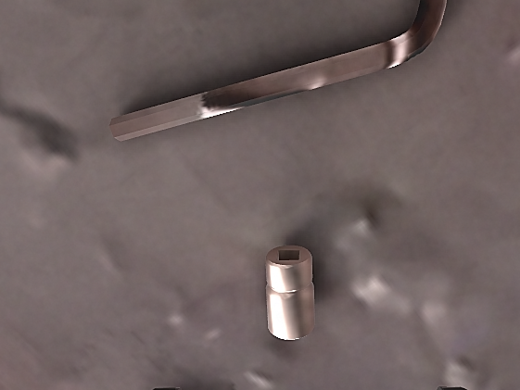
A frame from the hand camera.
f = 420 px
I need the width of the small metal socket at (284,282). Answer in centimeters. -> 1.5
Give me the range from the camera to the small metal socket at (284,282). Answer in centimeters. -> 12.3
